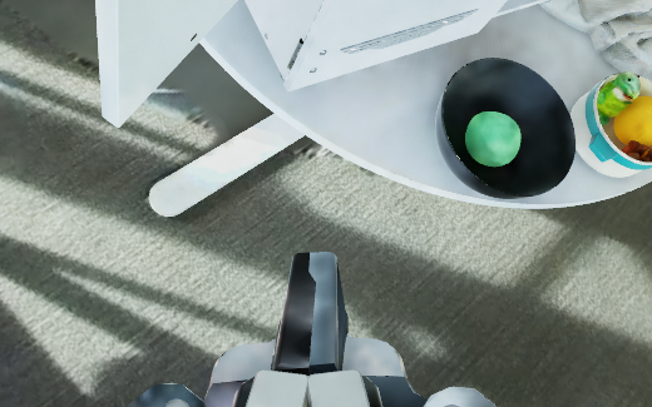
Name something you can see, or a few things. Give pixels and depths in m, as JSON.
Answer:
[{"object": "orange toy food", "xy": [647, 114], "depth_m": 0.786}, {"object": "green toy food", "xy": [502, 145], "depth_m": 0.711}]

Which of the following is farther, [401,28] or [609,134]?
[609,134]

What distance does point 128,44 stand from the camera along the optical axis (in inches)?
8.88

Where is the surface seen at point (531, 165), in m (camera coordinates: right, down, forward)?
(0.246, -0.045, 0.774)

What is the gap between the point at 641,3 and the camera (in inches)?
33.64

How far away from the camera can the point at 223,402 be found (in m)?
0.119

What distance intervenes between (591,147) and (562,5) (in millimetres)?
225

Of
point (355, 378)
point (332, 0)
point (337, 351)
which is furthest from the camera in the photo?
point (332, 0)

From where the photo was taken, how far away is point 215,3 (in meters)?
0.285

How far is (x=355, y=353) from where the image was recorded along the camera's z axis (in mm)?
128

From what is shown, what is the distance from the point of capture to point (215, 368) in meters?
0.126

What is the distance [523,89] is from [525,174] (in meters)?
0.103

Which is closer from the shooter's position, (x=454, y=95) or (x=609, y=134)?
(x=454, y=95)

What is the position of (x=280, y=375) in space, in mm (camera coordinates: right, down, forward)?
(-8, 29, 108)

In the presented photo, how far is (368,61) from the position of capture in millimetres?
672

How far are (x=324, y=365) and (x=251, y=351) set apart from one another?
16 millimetres

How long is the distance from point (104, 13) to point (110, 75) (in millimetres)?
38

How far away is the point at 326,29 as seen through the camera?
21.79 inches
